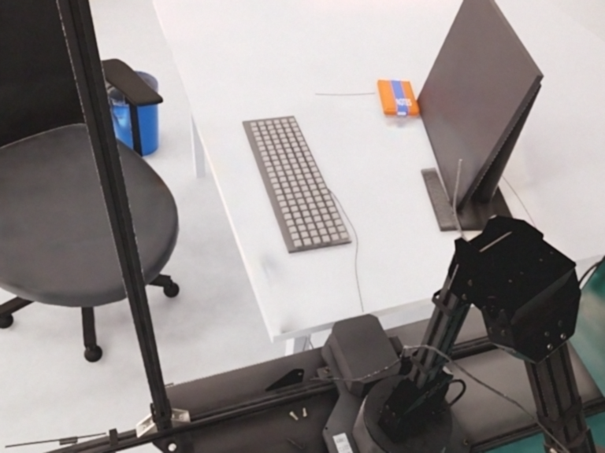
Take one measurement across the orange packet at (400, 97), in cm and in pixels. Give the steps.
Physical span ≈ 9.4 cm
Opposite edges: (379, 97), (415, 97)
Span in the image = 415 - 379 = 36 px
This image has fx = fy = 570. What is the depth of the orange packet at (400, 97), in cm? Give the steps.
Depth = focal length × physical span / span in the image = 570 × 9.4 / 36 = 148.8 cm
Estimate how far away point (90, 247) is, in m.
1.427
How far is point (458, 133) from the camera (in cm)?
126.8
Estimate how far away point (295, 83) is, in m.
1.558
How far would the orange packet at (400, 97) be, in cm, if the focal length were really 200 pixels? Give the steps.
Depth = focal length × physical span / span in the image = 200 × 9.4 / 36 = 52.2 cm
